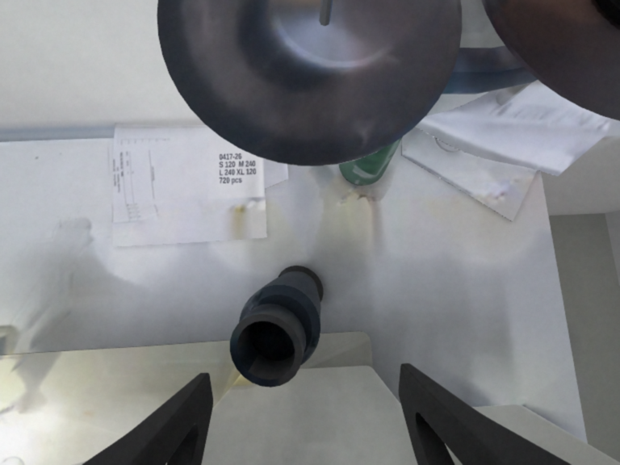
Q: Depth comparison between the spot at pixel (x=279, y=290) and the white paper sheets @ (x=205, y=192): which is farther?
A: The white paper sheets @ (x=205, y=192)
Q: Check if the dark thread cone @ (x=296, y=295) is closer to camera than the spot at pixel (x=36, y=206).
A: Yes
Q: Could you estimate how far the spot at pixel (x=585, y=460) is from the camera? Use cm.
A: 13.5 cm
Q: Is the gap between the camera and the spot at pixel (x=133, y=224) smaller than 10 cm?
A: No
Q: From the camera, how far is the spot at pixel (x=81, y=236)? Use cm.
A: 30.3 cm
